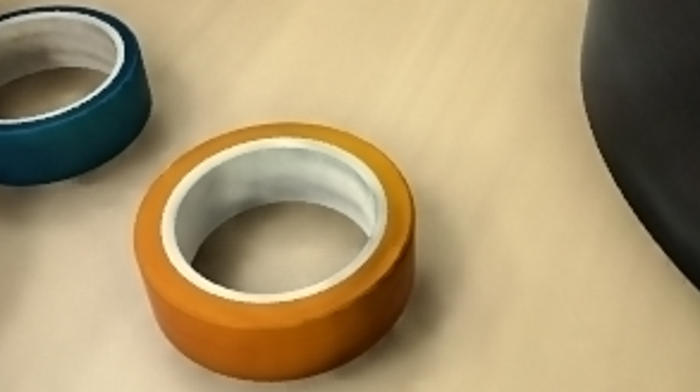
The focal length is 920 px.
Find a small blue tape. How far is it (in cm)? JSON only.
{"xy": [20, 163], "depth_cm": 12.9}
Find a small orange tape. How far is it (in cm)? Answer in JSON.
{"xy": [275, 321], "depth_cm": 10.2}
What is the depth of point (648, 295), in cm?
12.1
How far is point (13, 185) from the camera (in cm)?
13.2
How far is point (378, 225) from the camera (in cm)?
11.3
